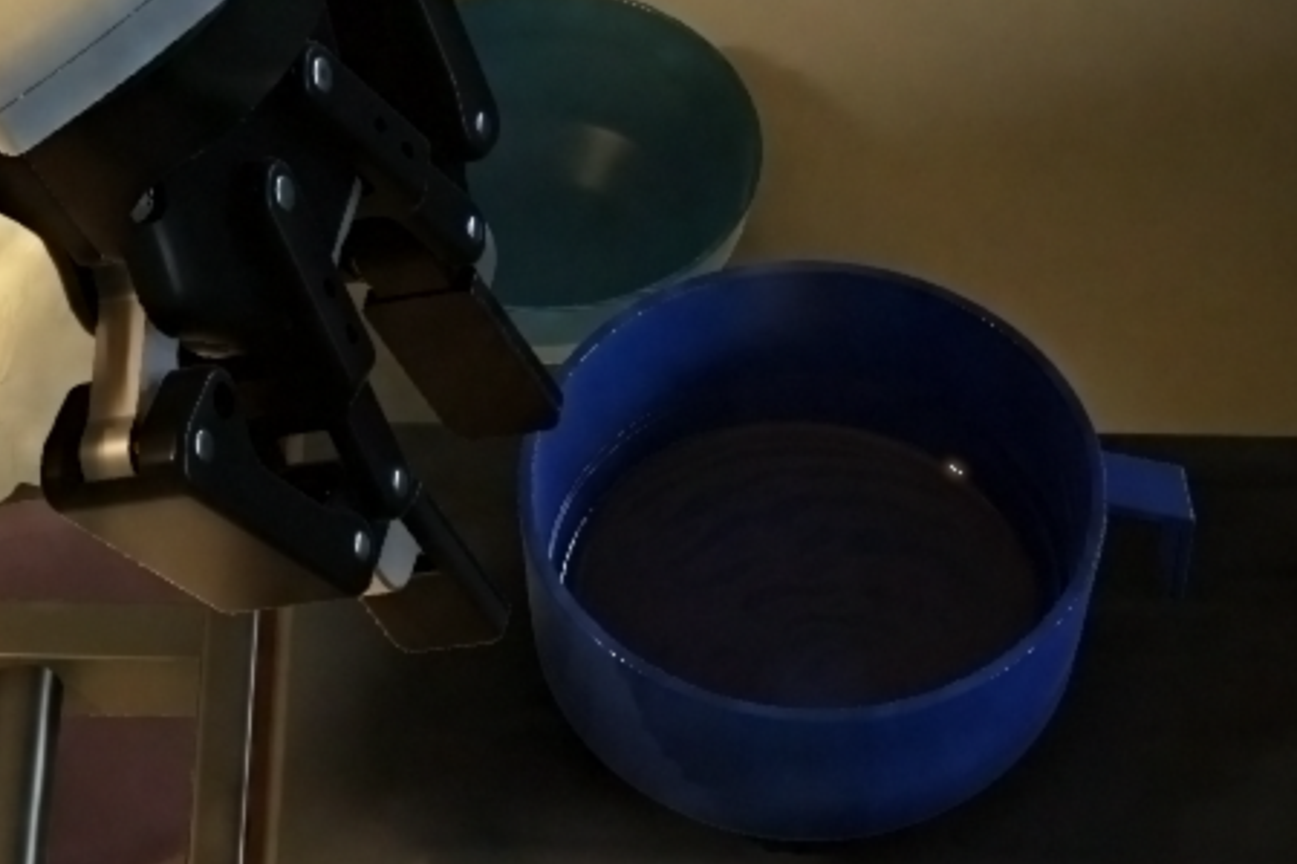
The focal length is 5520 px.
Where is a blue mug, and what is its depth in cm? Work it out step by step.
Position in the image: (792, 654)
Opposite edges: (595, 751), (1021, 332)
Size in pixels = √((1021 − 595)² + (751 − 332)²) = 598 px
Real size ≈ 11.3 cm
Depth = focal length × real size / size in pixels = 5520 × 11.3 / 598 = 104.3 cm
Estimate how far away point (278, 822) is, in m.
1.02
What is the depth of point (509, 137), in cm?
144.5
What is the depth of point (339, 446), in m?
0.90
